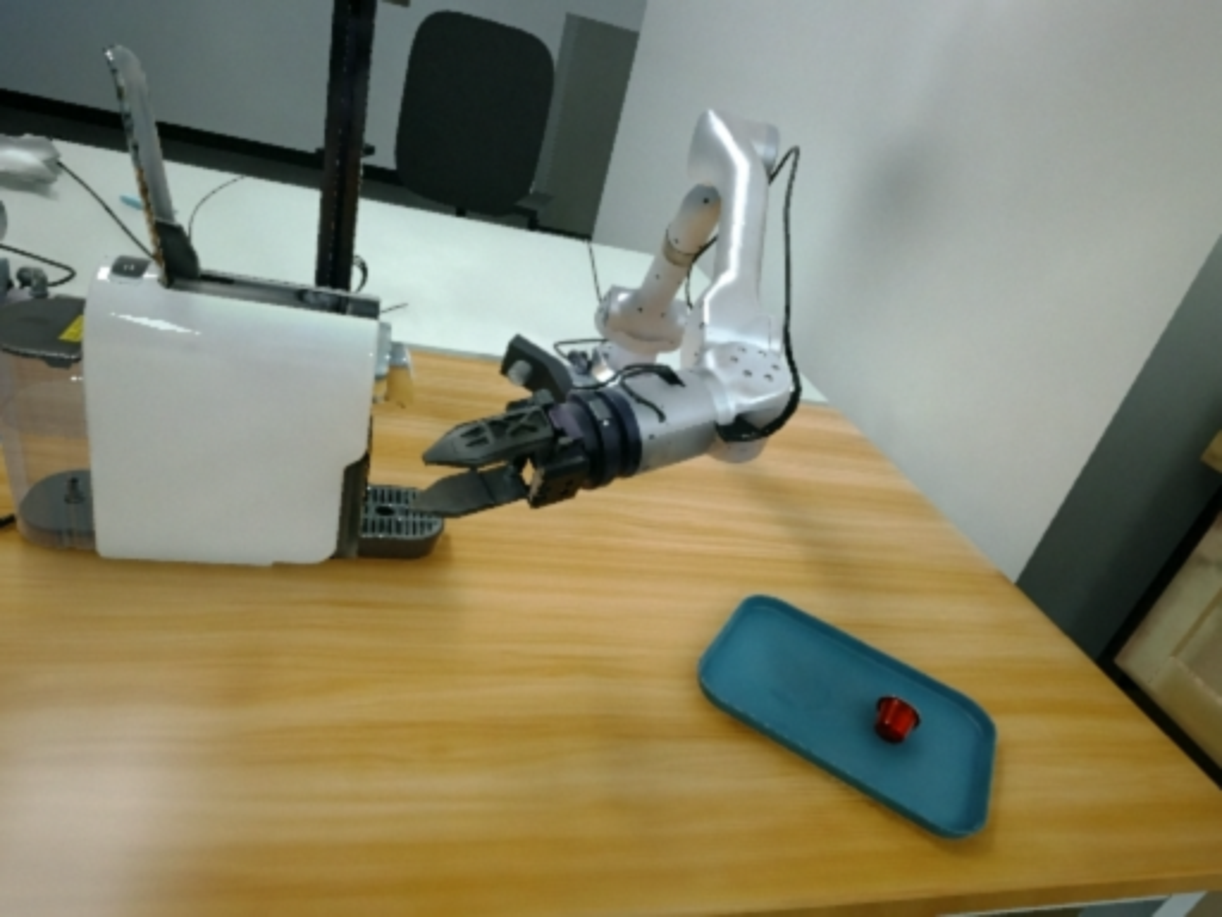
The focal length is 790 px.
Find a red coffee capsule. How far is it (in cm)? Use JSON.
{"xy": [893, 719], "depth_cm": 63.2}
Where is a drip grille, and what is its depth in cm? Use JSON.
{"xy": [402, 497], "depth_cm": 73.3}
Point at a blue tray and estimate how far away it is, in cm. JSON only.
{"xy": [764, 681], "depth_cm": 67.1}
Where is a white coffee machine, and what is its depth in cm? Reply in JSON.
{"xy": [175, 342], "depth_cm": 54.6}
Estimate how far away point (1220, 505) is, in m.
0.94
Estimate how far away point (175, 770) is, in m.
0.48
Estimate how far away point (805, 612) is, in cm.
74.9
